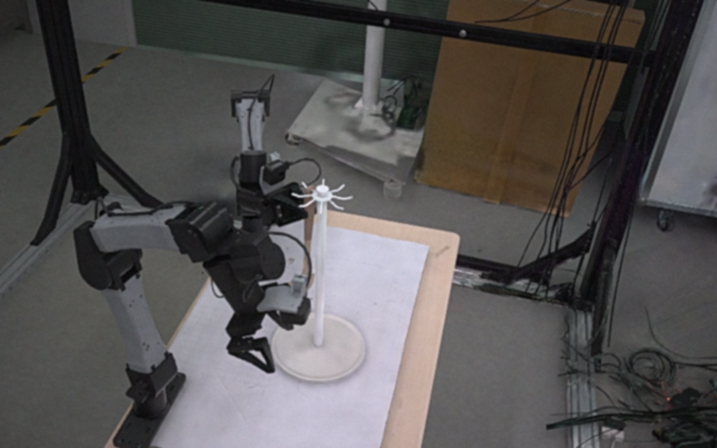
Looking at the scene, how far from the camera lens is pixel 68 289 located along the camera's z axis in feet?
8.86

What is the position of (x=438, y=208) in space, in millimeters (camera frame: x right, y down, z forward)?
(356, -69, 3275)

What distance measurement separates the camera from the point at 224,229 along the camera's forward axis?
1123 millimetres

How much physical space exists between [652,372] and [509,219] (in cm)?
94.7

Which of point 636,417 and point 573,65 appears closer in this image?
point 636,417

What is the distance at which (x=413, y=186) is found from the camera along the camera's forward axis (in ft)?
11.20

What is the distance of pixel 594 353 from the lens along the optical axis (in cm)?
251.9

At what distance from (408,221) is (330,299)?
1433 mm

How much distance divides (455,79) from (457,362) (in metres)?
1.26

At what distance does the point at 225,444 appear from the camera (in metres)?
1.43

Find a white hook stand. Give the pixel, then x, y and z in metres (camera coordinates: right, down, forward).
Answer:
(296, 357), at (-0.136, 0.292, 1.611)

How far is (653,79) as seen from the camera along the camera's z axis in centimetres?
223.3

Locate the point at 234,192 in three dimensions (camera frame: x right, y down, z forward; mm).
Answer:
(-552, -140, 3281)

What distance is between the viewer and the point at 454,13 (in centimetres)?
303.4

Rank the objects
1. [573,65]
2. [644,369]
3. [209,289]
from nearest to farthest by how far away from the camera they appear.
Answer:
[209,289]
[644,369]
[573,65]

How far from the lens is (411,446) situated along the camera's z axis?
147.7 centimetres

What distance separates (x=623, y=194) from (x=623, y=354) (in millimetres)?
577

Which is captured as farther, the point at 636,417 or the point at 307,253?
the point at 636,417
